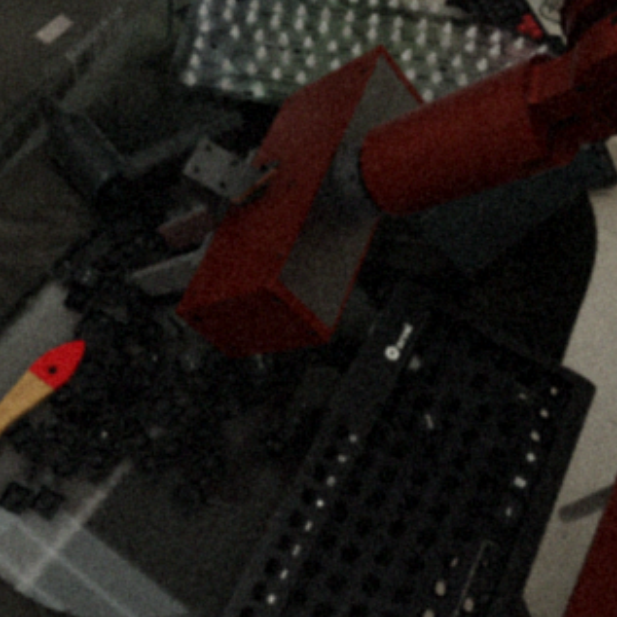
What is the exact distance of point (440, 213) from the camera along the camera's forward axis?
0.526 m

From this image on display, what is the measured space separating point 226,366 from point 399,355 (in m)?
0.118

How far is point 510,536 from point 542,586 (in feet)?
1.705

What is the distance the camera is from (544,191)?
54.6 centimetres

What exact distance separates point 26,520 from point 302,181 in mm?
263

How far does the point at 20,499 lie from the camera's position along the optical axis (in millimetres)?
415

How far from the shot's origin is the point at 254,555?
0.415 m

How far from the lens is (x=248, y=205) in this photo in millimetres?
386

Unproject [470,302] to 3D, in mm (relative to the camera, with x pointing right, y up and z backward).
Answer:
(117, 2, -556)

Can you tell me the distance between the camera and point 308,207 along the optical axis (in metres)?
0.340

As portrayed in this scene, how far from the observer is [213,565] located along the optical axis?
1.406 feet

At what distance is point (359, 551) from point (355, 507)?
0.095 feet

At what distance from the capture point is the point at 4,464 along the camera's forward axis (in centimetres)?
43.2

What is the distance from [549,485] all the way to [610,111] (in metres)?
0.279

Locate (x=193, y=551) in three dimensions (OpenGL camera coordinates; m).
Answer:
(-0.072, -0.152, -0.430)

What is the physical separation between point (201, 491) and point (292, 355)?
0.119 metres

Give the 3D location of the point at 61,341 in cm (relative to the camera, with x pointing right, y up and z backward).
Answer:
(-17.1, -2.3, -48.1)

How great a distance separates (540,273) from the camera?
58.4cm

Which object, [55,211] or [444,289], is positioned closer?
[55,211]
